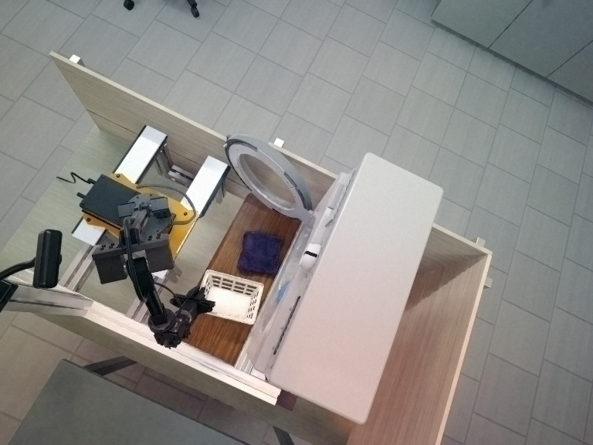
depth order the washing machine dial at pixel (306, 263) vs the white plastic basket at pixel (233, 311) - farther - the white plastic basket
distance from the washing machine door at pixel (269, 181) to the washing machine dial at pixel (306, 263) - 0.31 m
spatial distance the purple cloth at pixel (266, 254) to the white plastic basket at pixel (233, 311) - 0.17 m
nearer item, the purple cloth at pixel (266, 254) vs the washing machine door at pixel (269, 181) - the washing machine door
